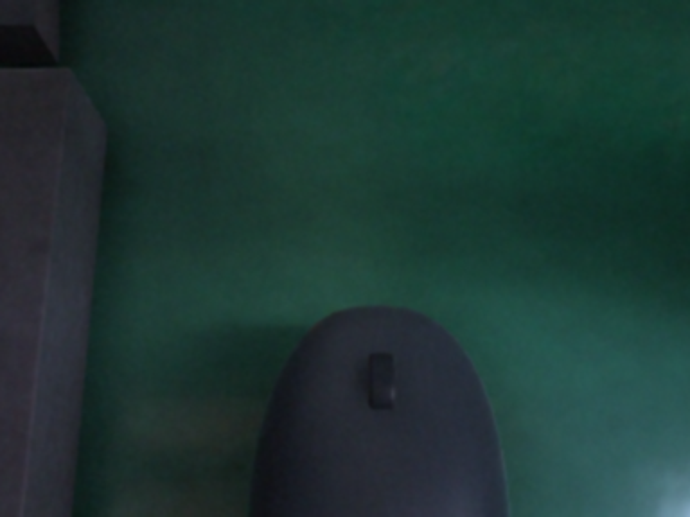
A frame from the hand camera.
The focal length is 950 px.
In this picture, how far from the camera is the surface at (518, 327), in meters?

0.269 meters.

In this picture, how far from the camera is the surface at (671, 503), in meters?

0.256 meters.

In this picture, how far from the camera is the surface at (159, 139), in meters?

0.284 meters.

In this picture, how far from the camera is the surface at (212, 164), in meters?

0.282 meters.

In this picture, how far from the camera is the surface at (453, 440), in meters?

0.206 meters.

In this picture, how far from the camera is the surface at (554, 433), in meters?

0.261 meters.

